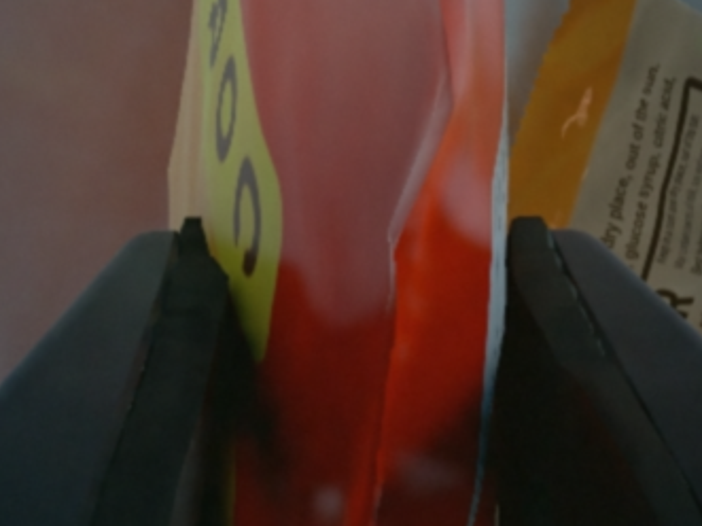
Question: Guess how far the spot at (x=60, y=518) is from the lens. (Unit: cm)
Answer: ~6.9 centimeters

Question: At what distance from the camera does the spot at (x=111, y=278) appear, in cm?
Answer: ~9.9 centimeters

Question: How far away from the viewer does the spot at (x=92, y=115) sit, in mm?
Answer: ~157 millimeters

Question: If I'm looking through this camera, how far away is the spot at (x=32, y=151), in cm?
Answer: ~15.0 centimeters

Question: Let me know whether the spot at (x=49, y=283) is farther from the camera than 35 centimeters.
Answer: No

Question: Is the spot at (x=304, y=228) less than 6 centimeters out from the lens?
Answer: No

